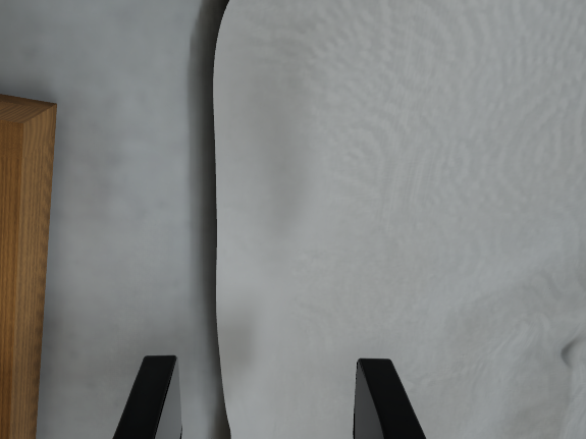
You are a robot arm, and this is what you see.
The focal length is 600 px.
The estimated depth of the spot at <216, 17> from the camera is 14 centimetres.
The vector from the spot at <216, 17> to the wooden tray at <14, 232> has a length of 7 centimetres.
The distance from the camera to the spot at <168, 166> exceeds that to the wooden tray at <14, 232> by 2 centimetres.
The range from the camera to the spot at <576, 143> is 15 centimetres.
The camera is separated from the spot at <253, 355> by 17 centimetres.
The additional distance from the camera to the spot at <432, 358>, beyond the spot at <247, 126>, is 3 centimetres.
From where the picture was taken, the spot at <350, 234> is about 16 centimetres away.
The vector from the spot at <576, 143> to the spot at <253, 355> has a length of 10 centimetres.
